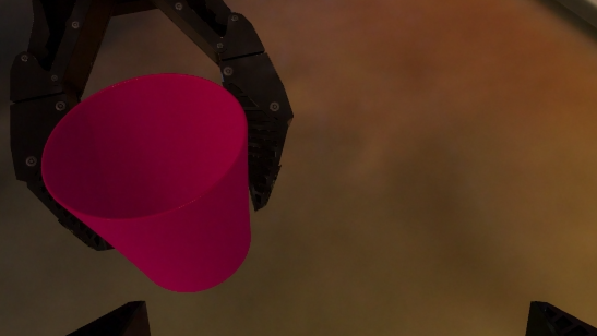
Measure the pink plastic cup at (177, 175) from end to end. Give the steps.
Real size ≈ 9.5 cm
Edge pixels: (86, 99), (250, 236)
Size in pixels = √((250 - 86)² + (236 - 99)²) = 214 px
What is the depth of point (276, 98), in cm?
23.4
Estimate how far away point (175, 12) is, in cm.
23.1
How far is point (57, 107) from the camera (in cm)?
21.7
